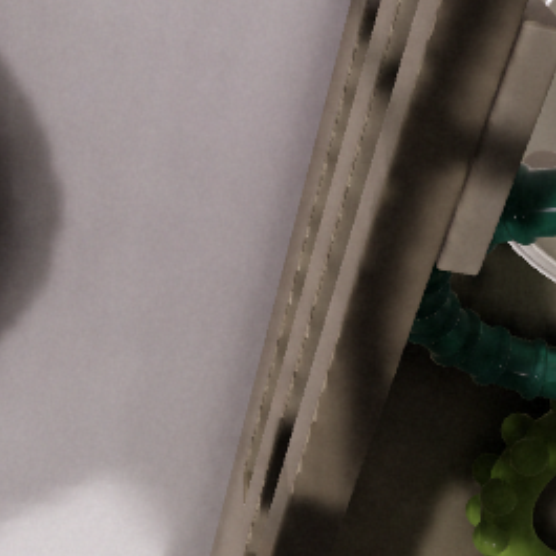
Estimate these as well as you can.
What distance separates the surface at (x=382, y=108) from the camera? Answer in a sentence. The z-distance from the camera to the surface at (x=382, y=108) is 11.9 centimetres.
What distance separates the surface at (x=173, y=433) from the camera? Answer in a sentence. The z-distance from the camera to the surface at (x=173, y=433) is 19.4 centimetres.
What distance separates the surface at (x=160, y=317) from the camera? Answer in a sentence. The z-distance from the camera to the surface at (x=160, y=317) is 17.8 centimetres.
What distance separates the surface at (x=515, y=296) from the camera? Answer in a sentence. The z-distance from the camera to the surface at (x=515, y=296) is 17.3 centimetres.
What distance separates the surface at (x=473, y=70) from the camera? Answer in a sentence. The z-distance from the camera to the surface at (x=473, y=70) is 9.7 centimetres.
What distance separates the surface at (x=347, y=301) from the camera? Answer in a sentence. The z-distance from the camera to the surface at (x=347, y=301) is 11.4 centimetres.
